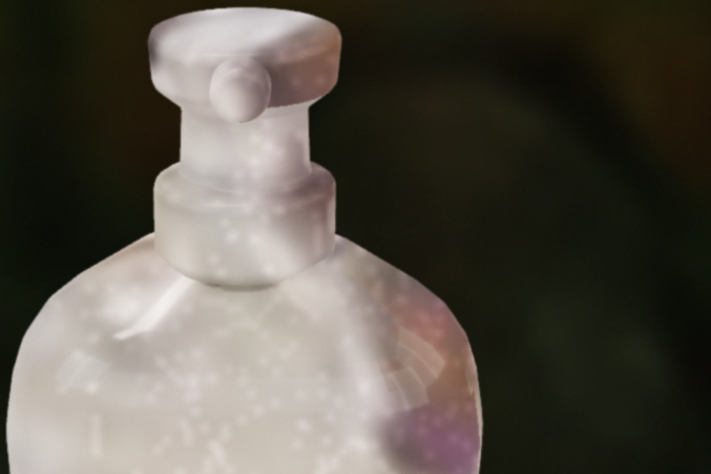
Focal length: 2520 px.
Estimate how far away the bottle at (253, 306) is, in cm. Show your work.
Real size ≈ 7.9 cm
Edges: (43, 306), (447, 306)
Size in the image = 447 - 43 = 404 px
Depth = focal length × real size / size in the image = 2520 × 7.9 / 404 = 49.3 cm
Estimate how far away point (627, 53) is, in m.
0.605
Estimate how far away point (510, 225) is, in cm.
61.2
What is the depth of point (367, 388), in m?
0.470
